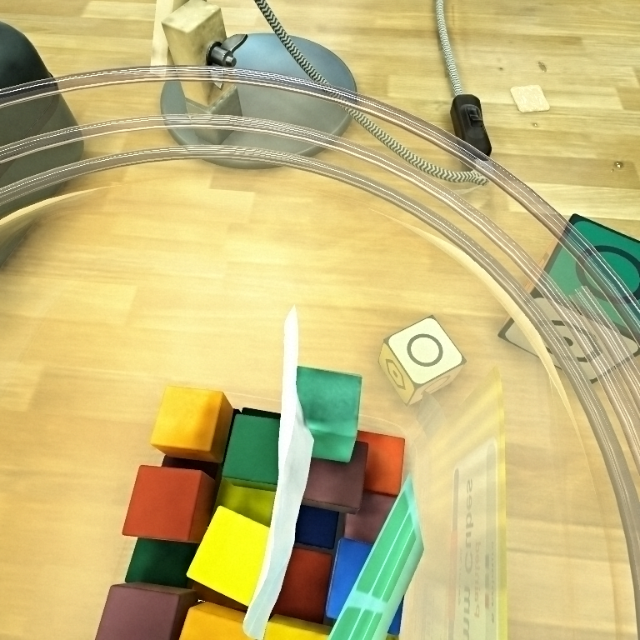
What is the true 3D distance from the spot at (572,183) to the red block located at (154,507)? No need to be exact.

32 centimetres

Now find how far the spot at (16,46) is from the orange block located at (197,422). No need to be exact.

24 centimetres

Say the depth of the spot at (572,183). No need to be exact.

31 centimetres

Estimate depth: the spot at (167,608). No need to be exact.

15 centimetres

